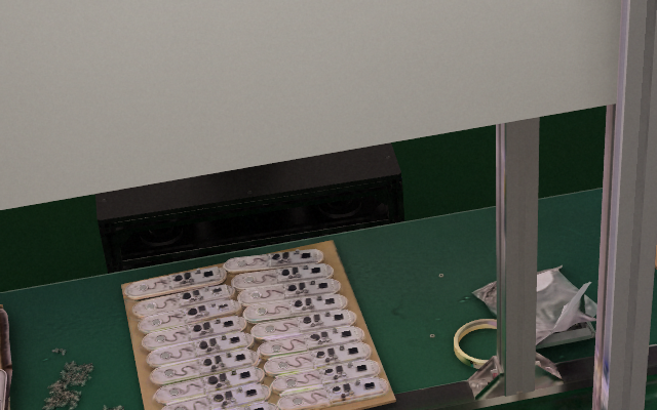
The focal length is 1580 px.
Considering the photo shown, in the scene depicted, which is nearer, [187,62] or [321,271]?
[187,62]

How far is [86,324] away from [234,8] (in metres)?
1.057

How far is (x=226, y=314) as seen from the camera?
7.114 ft

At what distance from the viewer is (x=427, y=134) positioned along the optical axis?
132.8 centimetres

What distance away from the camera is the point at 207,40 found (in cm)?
123.7

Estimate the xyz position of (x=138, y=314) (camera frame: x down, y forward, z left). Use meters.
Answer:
(0.151, 2.189, 0.263)

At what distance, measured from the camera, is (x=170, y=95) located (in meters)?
1.259

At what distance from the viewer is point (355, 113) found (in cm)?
130.2

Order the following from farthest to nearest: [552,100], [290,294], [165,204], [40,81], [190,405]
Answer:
[165,204] → [290,294] → [190,405] → [552,100] → [40,81]

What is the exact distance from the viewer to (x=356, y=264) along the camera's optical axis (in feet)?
7.415

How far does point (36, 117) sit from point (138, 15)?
118mm

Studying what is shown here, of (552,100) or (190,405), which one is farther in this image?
(190,405)

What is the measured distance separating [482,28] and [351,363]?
860mm

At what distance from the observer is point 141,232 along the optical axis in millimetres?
3049

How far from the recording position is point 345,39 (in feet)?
4.135

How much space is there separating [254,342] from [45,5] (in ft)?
3.289

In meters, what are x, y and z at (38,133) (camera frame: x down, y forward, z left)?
(-0.057, 1.255, 0.230)
